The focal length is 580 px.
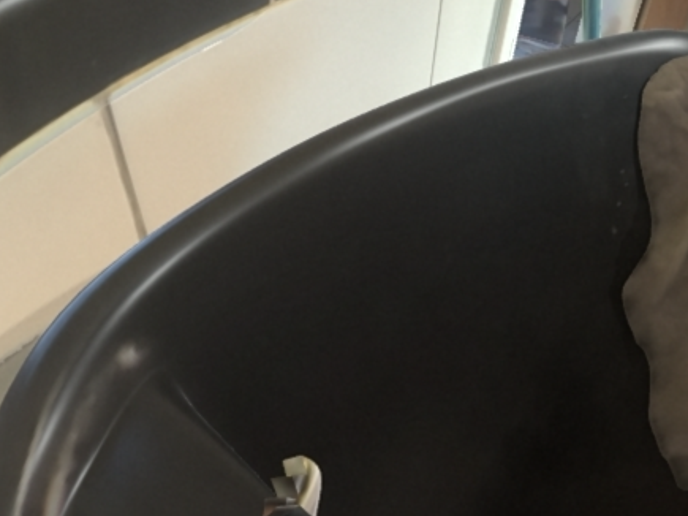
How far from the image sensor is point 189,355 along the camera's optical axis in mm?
203

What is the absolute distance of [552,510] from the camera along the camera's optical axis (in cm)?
34.0

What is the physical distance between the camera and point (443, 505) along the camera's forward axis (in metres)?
0.340

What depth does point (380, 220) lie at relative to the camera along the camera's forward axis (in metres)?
0.266

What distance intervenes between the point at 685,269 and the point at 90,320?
1.078ft

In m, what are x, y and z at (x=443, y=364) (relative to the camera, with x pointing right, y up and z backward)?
(0.056, -0.058, -0.315)

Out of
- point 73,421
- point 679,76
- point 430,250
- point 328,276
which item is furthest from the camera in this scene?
point 679,76

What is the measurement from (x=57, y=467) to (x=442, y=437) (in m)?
0.239

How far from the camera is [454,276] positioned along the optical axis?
302 mm

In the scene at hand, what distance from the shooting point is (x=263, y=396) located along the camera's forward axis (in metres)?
0.238

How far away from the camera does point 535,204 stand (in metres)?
0.317

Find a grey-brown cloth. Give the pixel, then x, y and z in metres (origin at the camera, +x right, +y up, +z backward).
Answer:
[685, 151], at (0.207, 0.074, -0.313)

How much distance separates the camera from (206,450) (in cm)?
16.1

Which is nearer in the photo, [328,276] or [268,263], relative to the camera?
[268,263]

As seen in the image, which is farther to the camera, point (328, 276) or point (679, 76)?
point (679, 76)

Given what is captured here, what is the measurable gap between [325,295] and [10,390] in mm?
141

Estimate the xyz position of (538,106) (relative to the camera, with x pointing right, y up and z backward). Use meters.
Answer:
(0.103, 0.084, -0.297)

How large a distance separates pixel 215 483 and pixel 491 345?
216mm
